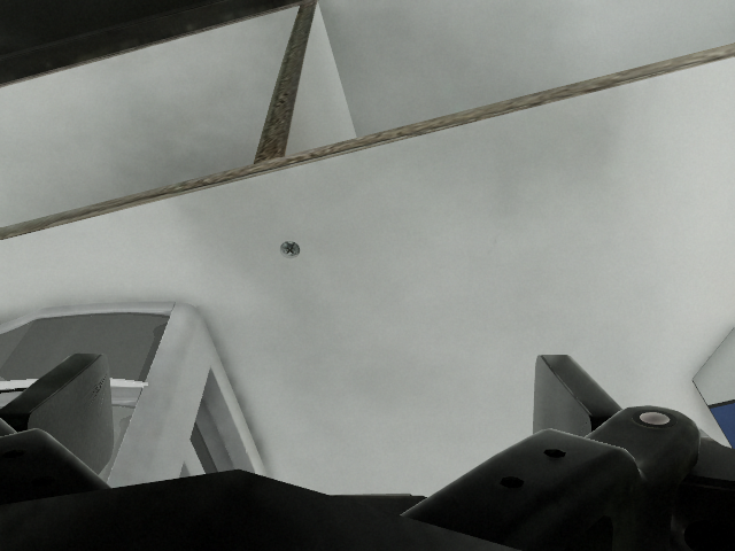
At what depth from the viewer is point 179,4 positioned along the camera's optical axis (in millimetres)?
592

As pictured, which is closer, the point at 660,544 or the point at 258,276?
the point at 660,544

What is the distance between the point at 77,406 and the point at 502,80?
0.493 meters

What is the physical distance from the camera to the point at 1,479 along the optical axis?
8.1cm

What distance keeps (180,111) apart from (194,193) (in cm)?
31.6

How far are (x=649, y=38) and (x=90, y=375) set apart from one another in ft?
1.721

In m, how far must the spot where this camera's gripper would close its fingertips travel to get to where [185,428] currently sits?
0.127

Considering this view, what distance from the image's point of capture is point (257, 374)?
13.22 inches

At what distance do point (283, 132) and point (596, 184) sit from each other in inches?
4.99

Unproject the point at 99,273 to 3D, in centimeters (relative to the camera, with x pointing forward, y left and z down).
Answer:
(30.9, 10.7, -0.1)

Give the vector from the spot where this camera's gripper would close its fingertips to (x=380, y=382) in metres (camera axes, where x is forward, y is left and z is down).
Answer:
(0.170, -0.015, 0.024)

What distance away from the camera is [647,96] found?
0.275 meters

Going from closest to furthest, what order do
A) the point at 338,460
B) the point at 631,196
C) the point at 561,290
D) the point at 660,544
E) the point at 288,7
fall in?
the point at 660,544
the point at 631,196
the point at 561,290
the point at 338,460
the point at 288,7

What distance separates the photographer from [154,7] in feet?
1.994

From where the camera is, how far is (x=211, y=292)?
1.030 ft

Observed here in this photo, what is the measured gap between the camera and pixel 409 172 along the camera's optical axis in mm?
288

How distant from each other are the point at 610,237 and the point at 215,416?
179 millimetres

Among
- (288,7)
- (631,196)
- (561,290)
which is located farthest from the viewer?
(288,7)

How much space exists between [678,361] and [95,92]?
44.8 cm

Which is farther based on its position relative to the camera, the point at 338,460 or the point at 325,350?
the point at 338,460

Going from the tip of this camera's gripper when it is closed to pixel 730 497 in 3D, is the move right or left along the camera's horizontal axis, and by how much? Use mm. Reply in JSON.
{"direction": "right", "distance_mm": 57}

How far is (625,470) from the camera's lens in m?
0.088

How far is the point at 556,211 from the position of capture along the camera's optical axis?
0.297 meters

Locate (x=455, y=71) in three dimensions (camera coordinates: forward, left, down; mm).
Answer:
(572, -65, -150)

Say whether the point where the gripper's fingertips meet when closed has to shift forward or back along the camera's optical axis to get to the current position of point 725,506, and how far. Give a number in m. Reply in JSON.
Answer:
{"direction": "back", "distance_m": 0.066}

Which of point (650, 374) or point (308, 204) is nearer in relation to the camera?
point (308, 204)

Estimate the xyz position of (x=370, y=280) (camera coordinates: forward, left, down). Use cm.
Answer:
(31.2, -0.1, 0.2)
